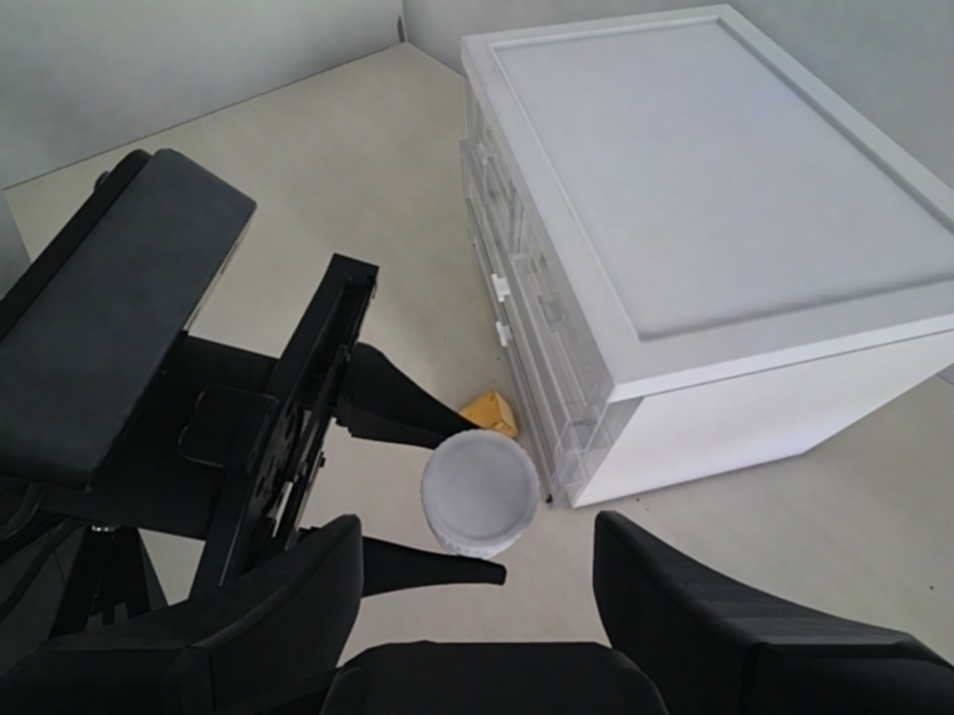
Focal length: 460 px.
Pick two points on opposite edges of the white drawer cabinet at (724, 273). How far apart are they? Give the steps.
Physical size ~ 39.4 cm
Edge pixels: (662, 12), (769, 460)
Apparent size = sqrt((769 - 662)**2 + (460 - 12)**2) = 461 px
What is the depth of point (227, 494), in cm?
12.7
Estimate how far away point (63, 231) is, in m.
0.085
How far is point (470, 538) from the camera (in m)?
0.128
